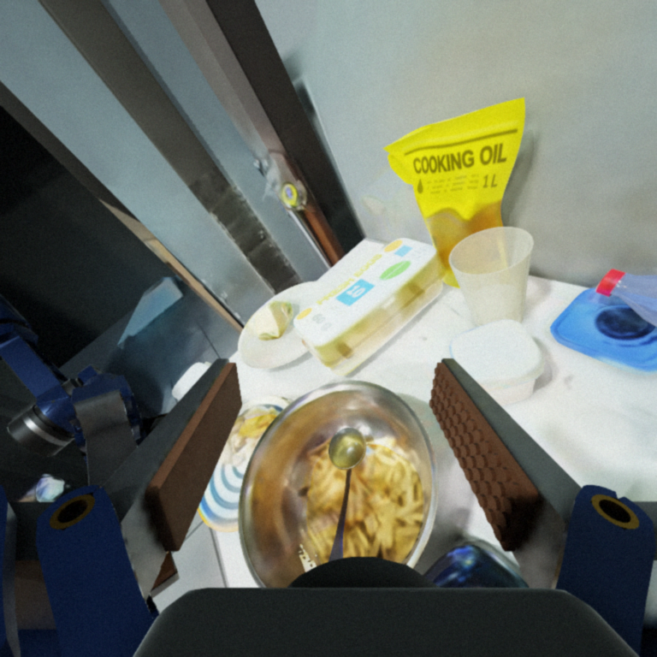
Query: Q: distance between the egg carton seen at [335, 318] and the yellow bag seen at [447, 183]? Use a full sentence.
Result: distance from the egg carton seen at [335, 318] to the yellow bag seen at [447, 183] is roughly 8.8 inches
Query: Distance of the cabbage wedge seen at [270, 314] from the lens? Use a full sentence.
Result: From the viewpoint of this photo, the cabbage wedge seen at [270, 314] is 23.4 inches away.
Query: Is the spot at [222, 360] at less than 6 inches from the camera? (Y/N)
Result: Y
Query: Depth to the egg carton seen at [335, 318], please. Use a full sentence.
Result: The egg carton seen at [335, 318] lies at roughly 16.5 inches from the camera.
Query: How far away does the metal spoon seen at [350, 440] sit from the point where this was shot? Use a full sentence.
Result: The distance between the lens and the metal spoon seen at [350, 440] is 14.8 inches.
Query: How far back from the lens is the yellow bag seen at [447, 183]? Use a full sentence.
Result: In camera coordinates, the yellow bag seen at [447, 183] has a depth of 13.9 inches.
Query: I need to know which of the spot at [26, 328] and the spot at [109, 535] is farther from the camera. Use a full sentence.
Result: Of the spot at [26, 328] and the spot at [109, 535], the one sitting further away is the spot at [26, 328].
